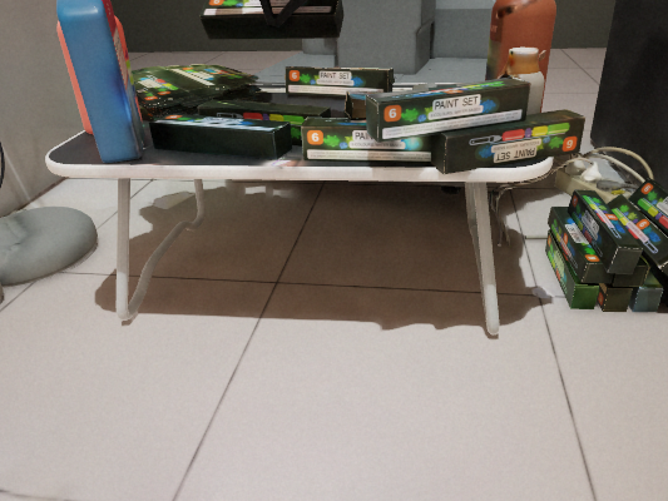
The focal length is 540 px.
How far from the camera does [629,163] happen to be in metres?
1.138

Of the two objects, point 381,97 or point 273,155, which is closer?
point 381,97

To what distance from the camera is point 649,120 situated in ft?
3.408

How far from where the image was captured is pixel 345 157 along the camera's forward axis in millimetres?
621

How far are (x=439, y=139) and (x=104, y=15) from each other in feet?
1.248

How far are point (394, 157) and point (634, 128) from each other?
2.522ft

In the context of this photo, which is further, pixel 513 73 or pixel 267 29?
pixel 267 29

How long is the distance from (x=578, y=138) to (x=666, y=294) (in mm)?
336

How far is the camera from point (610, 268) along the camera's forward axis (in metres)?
0.728

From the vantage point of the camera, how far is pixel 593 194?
2.757ft

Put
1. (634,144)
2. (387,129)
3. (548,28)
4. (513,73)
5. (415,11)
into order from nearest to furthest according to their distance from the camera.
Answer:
(387,129) < (513,73) < (548,28) < (415,11) < (634,144)

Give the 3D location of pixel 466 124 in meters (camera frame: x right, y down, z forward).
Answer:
(0.142, -0.134, 0.571)

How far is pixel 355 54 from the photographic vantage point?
109.9cm

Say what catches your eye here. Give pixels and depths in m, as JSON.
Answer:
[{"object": "paint set box", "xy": [224, 132], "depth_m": 0.641}, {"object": "large blue ink bottle", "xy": [123, 137], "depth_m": 0.642}]

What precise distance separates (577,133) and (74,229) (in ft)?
2.734

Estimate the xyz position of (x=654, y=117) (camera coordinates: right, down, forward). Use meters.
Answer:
(0.616, -0.256, 1.017)

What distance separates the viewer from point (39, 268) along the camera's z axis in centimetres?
92.9

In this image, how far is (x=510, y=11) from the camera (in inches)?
25.35
